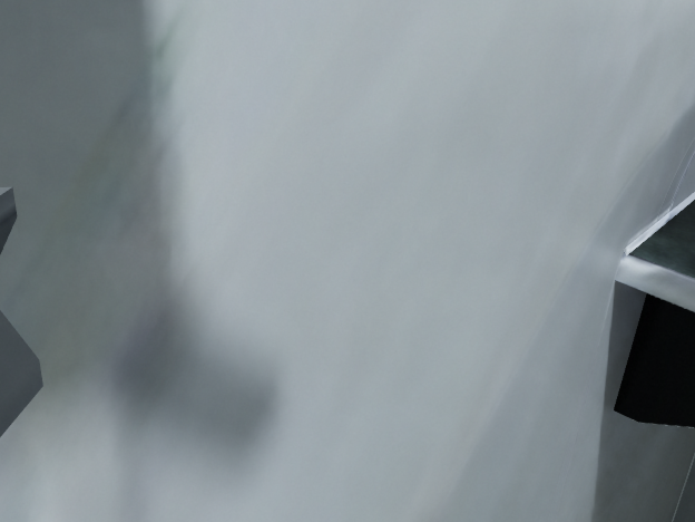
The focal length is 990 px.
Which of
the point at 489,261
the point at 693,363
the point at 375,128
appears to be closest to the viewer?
the point at 375,128

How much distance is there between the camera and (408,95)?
0.311m

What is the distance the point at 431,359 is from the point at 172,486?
0.148 meters

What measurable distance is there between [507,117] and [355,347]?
4.27 inches

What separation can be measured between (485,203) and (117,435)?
0.616 ft

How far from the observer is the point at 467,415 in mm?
466

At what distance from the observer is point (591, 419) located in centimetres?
67.7

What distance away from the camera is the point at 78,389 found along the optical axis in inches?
9.40

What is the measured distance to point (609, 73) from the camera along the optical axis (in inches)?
17.90

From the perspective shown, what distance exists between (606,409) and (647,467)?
0.270 meters

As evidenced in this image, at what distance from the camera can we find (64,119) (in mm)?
204

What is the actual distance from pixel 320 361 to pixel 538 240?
16.7 cm

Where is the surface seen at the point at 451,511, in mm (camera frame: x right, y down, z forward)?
(52, 125, 499)

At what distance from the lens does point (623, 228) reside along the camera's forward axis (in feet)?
1.865

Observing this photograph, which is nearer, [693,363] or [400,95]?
[400,95]

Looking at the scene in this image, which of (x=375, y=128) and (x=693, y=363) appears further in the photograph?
(x=693, y=363)

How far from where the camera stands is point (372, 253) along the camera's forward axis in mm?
331

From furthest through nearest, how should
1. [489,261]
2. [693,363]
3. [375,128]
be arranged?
[693,363]
[489,261]
[375,128]

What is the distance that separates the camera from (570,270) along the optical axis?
1.692 feet

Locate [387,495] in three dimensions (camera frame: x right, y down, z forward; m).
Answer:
(0.017, 0.098, 0.421)

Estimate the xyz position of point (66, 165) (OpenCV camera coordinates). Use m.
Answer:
(-0.058, -0.020, 0.209)

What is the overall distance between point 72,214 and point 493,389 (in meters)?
0.307
